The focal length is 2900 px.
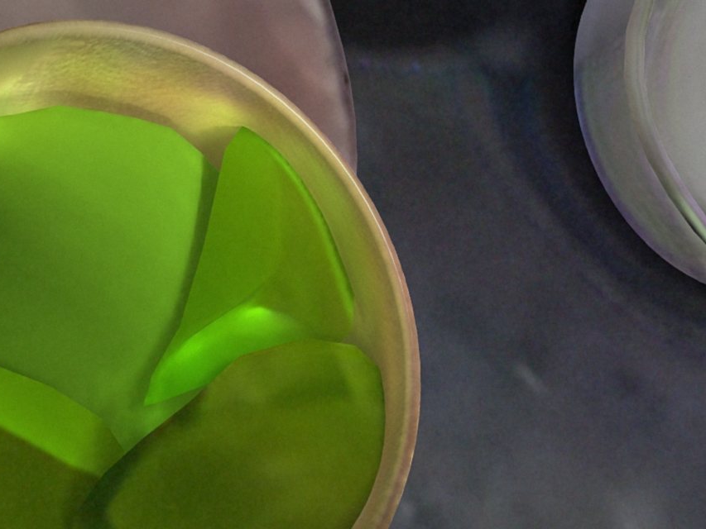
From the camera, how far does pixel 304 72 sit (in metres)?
0.59

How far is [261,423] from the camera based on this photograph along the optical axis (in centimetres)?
50.2

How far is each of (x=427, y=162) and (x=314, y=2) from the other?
10.9 centimetres

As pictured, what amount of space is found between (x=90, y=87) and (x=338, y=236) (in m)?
0.05

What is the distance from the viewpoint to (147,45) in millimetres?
504

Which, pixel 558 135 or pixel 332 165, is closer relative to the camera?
pixel 332 165

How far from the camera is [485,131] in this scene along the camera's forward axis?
27.86 inches

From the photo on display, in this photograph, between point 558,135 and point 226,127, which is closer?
point 226,127

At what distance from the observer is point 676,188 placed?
669 mm

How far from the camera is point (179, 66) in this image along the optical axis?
1.674 feet

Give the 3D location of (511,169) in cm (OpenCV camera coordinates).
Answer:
(3.9, -2.3, 70.9)

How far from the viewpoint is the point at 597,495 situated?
2.295 feet

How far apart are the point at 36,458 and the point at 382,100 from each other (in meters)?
0.23

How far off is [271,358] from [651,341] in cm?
22.9

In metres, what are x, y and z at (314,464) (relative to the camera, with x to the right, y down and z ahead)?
(-0.007, 0.035, 0.505)

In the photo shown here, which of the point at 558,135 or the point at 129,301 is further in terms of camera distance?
the point at 558,135

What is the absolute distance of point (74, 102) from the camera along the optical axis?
1.721 feet

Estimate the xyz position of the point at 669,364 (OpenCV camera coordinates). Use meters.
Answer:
(0.078, 0.025, 0.720)

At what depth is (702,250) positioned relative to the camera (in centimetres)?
71.1

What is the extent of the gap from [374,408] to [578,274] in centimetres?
20.5
